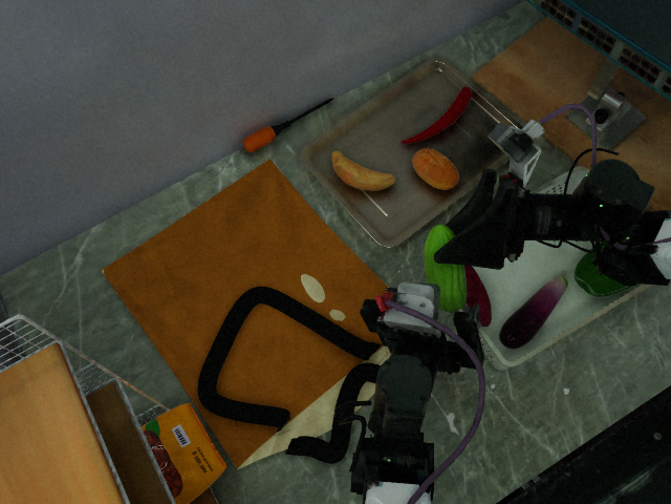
As the crow flies, the wire shelf rack located at <58, 447> to the flat orange-brown rectangle located at <265, 382> is 0.46 metres.
Seen from the camera, the round bread located at <445, 169> lies at a depth of 1.12 metres.
The straight-line distance between the purple eggplant located at <527, 313> and the red chili pepper located at <455, 107> is 0.39 metres.
Between pixel <636, 154> and the round bread located at <445, 169>, the distance is 0.34 metres.
From where the picture was taken, the flat orange-brown rectangle located at <265, 382> is about 1.01 metres away.
In this photo, of the red chili pepper located at <455, 107> and the purple eggplant located at <527, 313>, the one closer to the camera is the purple eggplant.
The distance from the camera to pixel <636, 154> is 1.16 metres.
The curved croissant located at <342, 163> and pixel <93, 309> are 0.47 metres apart.
